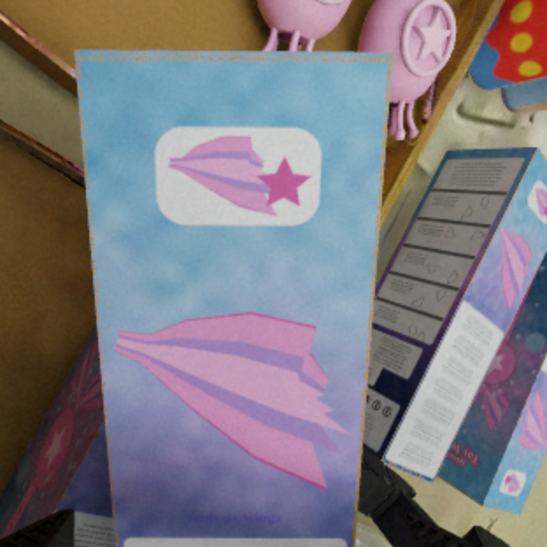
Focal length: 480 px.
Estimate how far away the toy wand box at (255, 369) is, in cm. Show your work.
True size ≈ 8.5 cm
Edges: (100, 369), (368, 370)
Size in pixels = √((368 - 100)² + (370 - 369)²) = 268 px
Depth = focal length × true size / size in pixels = 480 × 8.5 / 268 = 15.2 cm
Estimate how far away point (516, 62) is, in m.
0.473
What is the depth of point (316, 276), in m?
0.143
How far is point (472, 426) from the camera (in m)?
0.545
